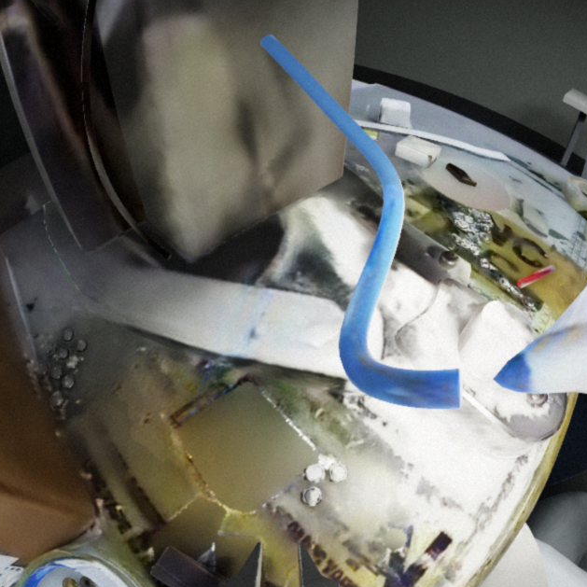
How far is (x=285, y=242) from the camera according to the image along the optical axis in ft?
0.77

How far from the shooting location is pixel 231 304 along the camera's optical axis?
202mm

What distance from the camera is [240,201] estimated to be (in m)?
0.22

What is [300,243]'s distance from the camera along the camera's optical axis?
0.771 feet

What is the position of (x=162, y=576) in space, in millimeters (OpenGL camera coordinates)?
(-61, -132, -113)

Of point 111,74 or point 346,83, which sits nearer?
point 111,74

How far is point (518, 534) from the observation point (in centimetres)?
14.0

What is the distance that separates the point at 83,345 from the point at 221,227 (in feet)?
0.41

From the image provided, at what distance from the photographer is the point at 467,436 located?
0.544ft

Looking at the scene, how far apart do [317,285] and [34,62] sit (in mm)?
220

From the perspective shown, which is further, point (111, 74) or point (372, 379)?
point (111, 74)

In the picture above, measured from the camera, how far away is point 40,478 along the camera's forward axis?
106mm

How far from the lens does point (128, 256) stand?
0.754ft

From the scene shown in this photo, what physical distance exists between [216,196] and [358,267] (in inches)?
4.02

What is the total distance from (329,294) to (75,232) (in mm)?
185

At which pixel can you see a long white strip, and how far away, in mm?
[474, 148], 422 mm

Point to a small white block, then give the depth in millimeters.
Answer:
[394,115], 448 millimeters

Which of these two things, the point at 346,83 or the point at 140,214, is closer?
the point at 346,83

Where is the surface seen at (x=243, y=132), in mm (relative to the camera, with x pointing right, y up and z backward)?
(-29, 95, -185)
